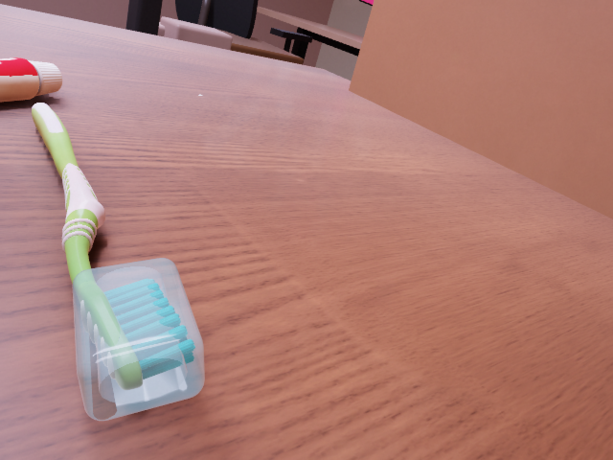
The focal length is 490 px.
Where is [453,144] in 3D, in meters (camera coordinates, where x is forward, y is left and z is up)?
(0.516, -0.155, 0.090)

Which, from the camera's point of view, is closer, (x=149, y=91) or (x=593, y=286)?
(x=593, y=286)

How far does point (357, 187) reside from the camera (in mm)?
291

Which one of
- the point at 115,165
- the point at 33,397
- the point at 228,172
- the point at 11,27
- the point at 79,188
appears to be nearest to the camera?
the point at 33,397

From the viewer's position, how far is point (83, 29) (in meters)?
0.517

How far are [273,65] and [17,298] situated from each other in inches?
23.96

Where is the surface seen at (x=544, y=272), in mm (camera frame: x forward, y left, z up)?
(251, -122, -22)

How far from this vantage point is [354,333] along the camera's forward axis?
0.155m

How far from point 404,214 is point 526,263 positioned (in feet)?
0.221

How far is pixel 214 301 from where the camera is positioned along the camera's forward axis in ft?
0.487

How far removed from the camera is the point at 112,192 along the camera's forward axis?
195 millimetres

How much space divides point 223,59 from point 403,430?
0.557m

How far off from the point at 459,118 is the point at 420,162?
16.1 centimetres

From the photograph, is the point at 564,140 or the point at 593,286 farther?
the point at 564,140

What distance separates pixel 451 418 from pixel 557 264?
171 millimetres

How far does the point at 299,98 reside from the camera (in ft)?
1.660

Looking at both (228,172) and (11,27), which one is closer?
(228,172)

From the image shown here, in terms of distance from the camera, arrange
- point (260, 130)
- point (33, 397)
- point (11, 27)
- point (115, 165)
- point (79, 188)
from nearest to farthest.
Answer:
point (33, 397)
point (79, 188)
point (115, 165)
point (260, 130)
point (11, 27)

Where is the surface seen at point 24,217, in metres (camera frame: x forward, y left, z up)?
(0.160, 0.094, 0.004)

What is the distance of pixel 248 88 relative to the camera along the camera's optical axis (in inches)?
18.71

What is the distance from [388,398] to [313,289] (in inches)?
1.98

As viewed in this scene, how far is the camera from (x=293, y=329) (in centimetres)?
14.7

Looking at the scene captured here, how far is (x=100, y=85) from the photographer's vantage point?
33.3cm
